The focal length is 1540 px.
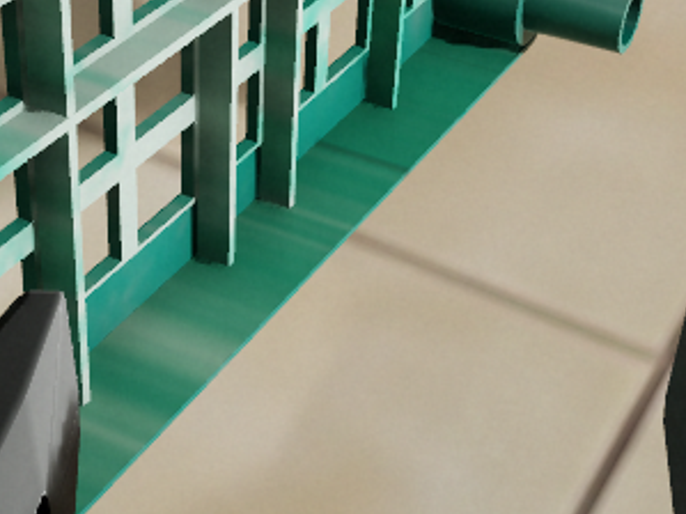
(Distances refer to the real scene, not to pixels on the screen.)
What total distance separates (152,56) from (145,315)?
2.06 inches

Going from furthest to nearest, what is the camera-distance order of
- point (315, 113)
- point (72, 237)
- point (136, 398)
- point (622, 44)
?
point (622, 44) → point (315, 113) → point (136, 398) → point (72, 237)

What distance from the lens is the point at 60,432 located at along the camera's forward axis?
4.29 inches

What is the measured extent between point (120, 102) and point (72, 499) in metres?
0.125

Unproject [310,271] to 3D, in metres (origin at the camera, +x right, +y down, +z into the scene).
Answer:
(-0.006, 0.003, 0.271)

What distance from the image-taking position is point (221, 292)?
264mm

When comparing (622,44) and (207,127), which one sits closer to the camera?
(207,127)

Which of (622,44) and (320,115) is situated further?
(622,44)

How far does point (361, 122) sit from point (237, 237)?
0.162 ft

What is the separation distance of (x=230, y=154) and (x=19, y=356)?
0.525ft

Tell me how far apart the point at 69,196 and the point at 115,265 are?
33 millimetres

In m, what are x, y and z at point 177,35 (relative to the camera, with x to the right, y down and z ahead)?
(-0.025, -0.033, 0.230)

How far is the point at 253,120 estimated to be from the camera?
27.8cm

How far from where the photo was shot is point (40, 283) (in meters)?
0.227

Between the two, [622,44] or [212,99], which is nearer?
[212,99]

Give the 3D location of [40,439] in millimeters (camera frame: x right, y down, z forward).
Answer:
(-20, 12, 100)

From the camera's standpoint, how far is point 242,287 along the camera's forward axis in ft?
0.872

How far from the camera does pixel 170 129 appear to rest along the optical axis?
0.249m

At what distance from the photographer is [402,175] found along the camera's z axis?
0.981 feet

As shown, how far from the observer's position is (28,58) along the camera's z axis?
8.10 inches

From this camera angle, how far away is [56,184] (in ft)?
0.707

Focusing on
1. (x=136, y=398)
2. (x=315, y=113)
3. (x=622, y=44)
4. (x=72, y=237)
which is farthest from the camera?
(x=622, y=44)

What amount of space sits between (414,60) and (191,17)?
0.111 metres
